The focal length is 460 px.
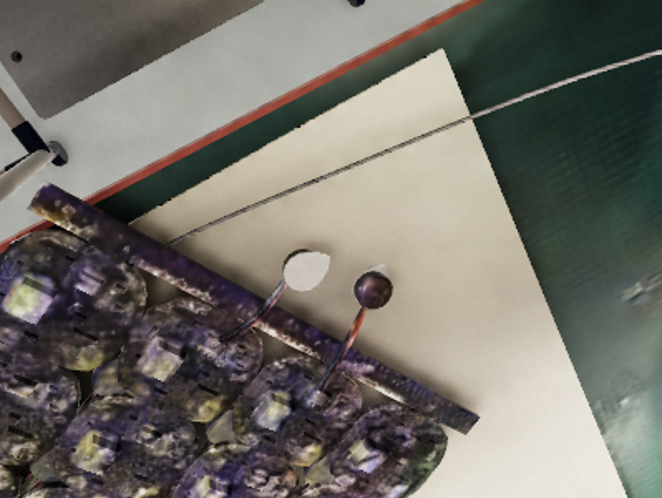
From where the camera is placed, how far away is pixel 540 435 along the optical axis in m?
0.13

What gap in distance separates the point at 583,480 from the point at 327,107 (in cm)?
12.3

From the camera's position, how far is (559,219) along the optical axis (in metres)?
0.11

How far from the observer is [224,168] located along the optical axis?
80 millimetres

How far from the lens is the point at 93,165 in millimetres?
771

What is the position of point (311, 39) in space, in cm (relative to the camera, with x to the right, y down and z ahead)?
(-4.2, -39.6, 80.2)

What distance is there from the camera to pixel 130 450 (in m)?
0.09

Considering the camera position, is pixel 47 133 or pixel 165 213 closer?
pixel 165 213

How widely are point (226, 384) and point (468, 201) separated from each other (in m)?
0.06

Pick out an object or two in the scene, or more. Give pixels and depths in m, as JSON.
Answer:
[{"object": "dark square panel", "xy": [5, 407], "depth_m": 0.082}]

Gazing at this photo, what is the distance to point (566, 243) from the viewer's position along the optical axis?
0.370 feet

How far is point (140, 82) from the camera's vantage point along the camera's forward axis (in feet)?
2.42

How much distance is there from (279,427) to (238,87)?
0.79 metres

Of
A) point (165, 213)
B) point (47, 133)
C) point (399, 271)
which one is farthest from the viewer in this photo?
point (47, 133)

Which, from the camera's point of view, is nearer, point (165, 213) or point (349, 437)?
point (165, 213)

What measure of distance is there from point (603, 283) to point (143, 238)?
10.5cm

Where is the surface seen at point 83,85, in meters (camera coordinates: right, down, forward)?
(-0.232, -0.152, 0.377)

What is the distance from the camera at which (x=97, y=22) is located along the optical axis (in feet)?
1.17
